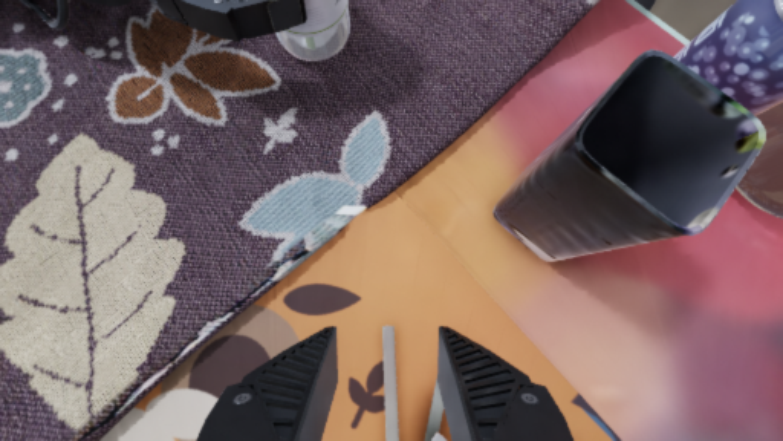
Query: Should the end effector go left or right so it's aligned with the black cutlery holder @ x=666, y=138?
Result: right
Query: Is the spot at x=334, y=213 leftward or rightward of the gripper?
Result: left
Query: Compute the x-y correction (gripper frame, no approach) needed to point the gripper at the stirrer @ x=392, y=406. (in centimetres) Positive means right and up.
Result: [0.2, -7.5]
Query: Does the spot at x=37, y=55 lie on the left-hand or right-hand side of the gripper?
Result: left
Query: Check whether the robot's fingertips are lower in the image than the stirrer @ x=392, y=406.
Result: no
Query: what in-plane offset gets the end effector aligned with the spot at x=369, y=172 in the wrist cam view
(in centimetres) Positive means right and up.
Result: [-1.6, 7.9]
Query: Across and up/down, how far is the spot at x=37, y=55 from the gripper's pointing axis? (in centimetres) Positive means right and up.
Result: [-30.4, 17.8]
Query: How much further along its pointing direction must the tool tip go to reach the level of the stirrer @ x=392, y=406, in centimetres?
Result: 6.2
